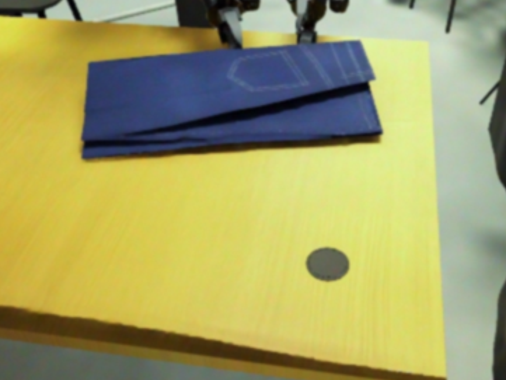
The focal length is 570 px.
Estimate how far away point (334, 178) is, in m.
0.894
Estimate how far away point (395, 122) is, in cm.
100.5
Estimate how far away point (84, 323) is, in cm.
69.9
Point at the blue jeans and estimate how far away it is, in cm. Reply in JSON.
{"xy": [331, 83], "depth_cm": 100.6}
